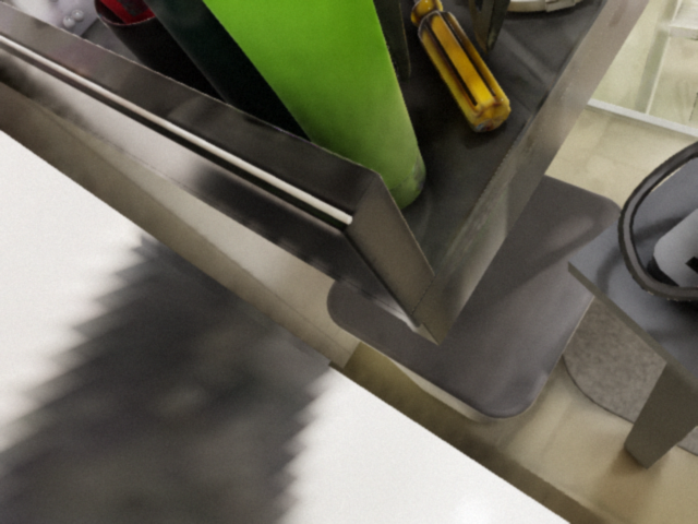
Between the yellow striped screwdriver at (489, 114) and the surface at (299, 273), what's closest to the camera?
The yellow striped screwdriver at (489, 114)
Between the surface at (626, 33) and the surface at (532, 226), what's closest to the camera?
The surface at (626, 33)
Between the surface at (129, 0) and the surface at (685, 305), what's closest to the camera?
The surface at (685, 305)
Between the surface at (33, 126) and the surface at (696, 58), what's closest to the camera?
The surface at (33, 126)
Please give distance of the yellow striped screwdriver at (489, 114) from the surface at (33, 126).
Around 16.7in
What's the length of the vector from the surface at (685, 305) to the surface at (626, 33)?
Around 8.3in
